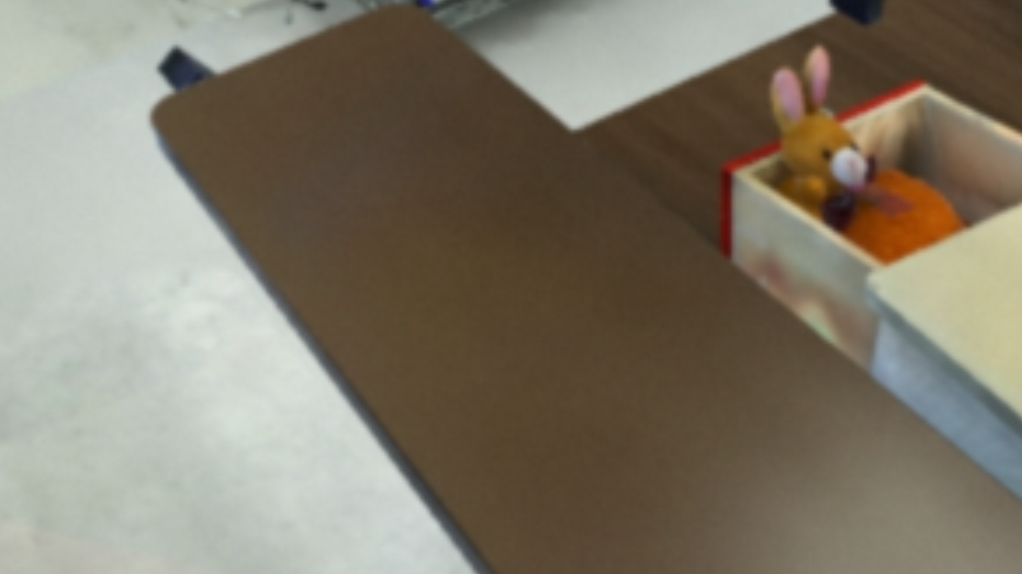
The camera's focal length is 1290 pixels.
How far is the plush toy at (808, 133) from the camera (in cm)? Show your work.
Actual size ~ 7.1 cm
Endpoints: (775, 74), (854, 213)
Apparent size = sqrt((854 - 775)**2 + (213 - 74)**2) = 160 px
Distance = focal length * actual size / apparent size = 1290 * 7.1 / 160 = 57.2 cm
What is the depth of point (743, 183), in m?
0.574
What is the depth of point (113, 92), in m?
2.165
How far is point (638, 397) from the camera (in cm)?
44.1
